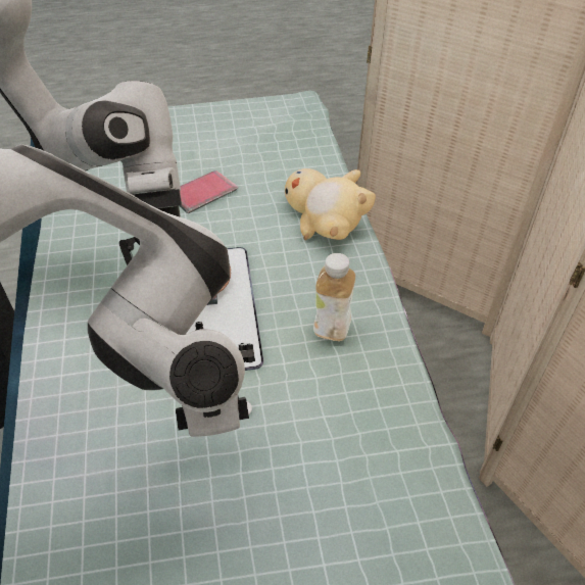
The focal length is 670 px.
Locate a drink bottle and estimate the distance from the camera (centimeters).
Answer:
(337, 304), 110.9 centimeters

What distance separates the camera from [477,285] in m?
2.002

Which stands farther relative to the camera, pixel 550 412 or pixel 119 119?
pixel 550 412

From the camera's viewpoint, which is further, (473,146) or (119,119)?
(473,146)

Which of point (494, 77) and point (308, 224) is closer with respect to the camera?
point (308, 224)

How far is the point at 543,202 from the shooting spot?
164.0 centimetres

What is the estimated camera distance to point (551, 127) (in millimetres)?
1555

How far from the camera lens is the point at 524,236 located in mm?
1793

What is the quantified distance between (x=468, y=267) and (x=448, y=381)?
341 mm

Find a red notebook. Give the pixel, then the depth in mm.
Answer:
[215, 189], 1454 mm

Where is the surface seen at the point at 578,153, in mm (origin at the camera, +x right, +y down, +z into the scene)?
(580, -282, 1368)

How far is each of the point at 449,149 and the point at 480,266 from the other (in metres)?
0.383

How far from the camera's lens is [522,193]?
5.628 ft

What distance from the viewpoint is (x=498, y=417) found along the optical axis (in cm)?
169.7

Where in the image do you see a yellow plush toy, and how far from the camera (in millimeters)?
(337, 216), 1298 millimeters

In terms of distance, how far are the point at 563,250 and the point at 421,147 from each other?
0.581 meters

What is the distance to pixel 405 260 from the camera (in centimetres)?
210.1

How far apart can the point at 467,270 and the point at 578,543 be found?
797mm

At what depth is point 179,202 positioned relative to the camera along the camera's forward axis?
104.9cm

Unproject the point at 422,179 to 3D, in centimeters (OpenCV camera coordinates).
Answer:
(35.8, -31.3, 186.1)
